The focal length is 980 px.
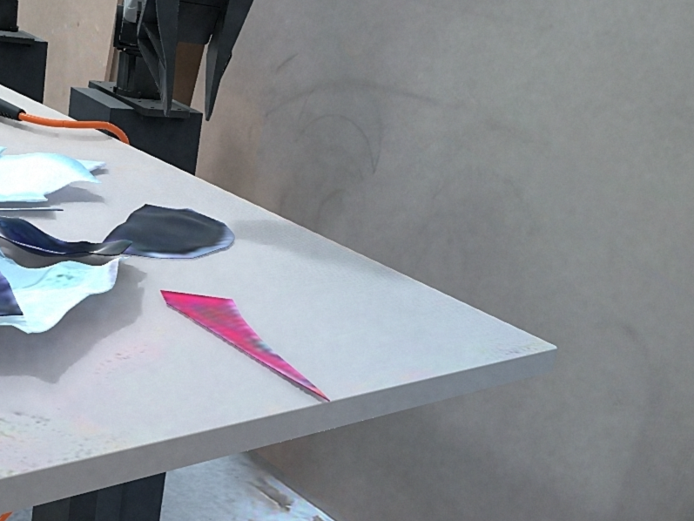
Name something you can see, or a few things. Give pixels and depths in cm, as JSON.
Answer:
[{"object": "dark scrap", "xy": [171, 228], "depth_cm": 80.8}, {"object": "red triangular scrap", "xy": [219, 323], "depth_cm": 62.5}, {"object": "orange hose", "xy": [121, 135], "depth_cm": 113.5}]

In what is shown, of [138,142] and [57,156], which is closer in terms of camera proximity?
[57,156]

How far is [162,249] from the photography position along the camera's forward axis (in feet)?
2.466

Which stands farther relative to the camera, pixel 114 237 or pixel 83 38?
pixel 83 38

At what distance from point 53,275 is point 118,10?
2.571 feet

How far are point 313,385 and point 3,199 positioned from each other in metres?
0.349

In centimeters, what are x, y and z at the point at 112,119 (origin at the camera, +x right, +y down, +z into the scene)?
(-31.4, -18.8, 131.2)

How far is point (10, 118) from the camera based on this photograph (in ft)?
3.555

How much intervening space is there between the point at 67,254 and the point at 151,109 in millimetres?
685

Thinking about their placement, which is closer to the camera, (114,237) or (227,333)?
(227,333)

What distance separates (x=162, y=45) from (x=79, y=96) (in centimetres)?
65.0

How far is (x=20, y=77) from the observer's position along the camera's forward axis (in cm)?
183.2

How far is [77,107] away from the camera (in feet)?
4.563

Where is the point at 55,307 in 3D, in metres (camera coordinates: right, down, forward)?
(-0.164, 0.027, 0.552)

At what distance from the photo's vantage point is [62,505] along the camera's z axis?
1502 millimetres

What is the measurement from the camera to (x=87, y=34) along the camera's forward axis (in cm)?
262.7

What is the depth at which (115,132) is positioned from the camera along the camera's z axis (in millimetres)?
1127

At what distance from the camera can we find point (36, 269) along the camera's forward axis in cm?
64.8
